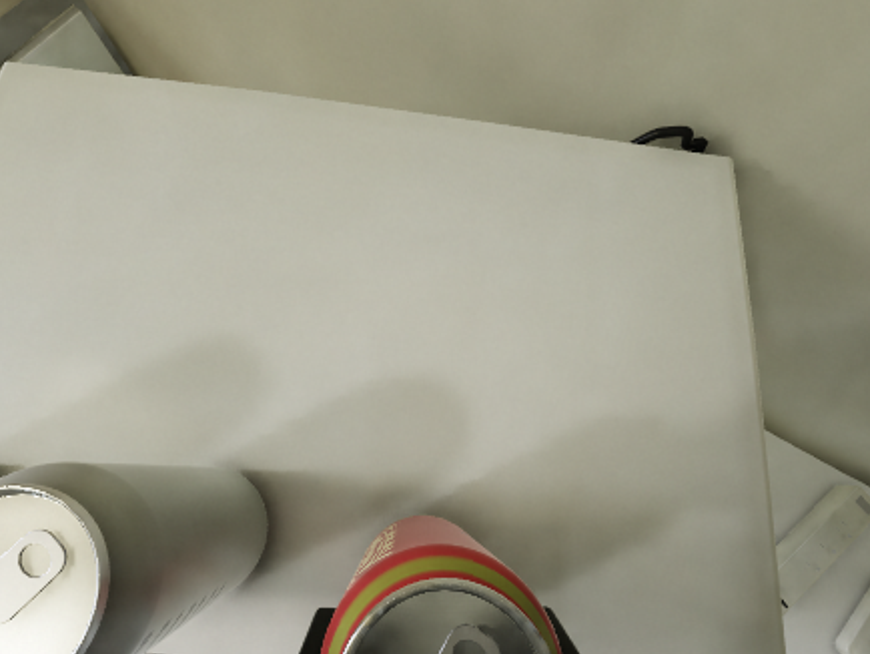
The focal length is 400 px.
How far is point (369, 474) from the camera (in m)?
0.224
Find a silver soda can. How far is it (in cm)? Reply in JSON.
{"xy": [119, 560], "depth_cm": 10.6}
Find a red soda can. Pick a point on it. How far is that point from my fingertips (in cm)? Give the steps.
Where the fingertips would meet: at (434, 624), depth ≈ 13.7 cm
Red soda can: at (405, 650), depth ≈ 9.7 cm
Ahead = object depth - fingertip depth = 9.7 - 13.7 = -4.0 cm
Right of the fingertips ≈ -0.9 cm
Down from the fingertips ≈ -1.9 cm
Distance = √(ahead² + right² + down²) = √((-4.0)² + (-0.9)² + (-1.9)²) = 4.5 cm
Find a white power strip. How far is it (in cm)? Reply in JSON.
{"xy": [820, 534], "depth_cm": 49.8}
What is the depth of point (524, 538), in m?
0.219
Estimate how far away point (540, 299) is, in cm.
25.2
